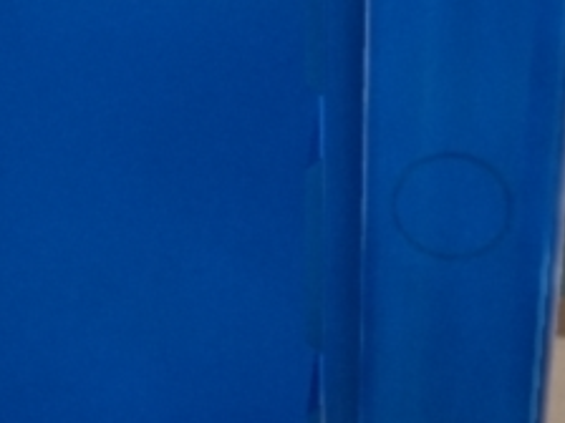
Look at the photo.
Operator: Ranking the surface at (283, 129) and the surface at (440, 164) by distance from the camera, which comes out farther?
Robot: The surface at (283, 129)
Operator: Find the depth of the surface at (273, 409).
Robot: 0.412 m
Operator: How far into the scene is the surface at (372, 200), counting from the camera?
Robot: 0.144 m
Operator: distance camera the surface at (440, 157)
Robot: 0.140 m
